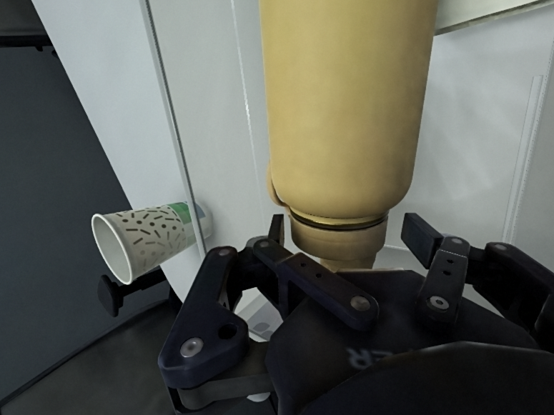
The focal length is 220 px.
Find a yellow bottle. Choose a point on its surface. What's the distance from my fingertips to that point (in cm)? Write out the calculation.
Where the fingertips would meet: at (341, 218), depth ≈ 17.1 cm
Yellow bottle: at (337, 168), depth ≈ 10.6 cm
Forward = object depth − fingertip depth = 10.6 − 17.1 = -6.5 cm
Right of the fingertips ≈ -1.1 cm
Down from the fingertips ≈ -2.7 cm
Total distance = √(forward² + right² + down²) = √((-6.5)² + (-1.1)² + (-2.7)²) = 7.1 cm
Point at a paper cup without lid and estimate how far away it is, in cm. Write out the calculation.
Location: (137, 236)
Edge pixels: (138, 209), (152, 268)
Size in pixels = √((152 − 138)² + (268 − 209)²) = 61 px
Real size ≈ 7.3 cm
Distance from the camera = focal length × real size / size in pixels = 220 × 7.3 / 61 = 26.3 cm
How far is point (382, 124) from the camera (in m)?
0.100
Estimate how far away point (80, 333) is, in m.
1.048
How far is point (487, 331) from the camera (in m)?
0.069
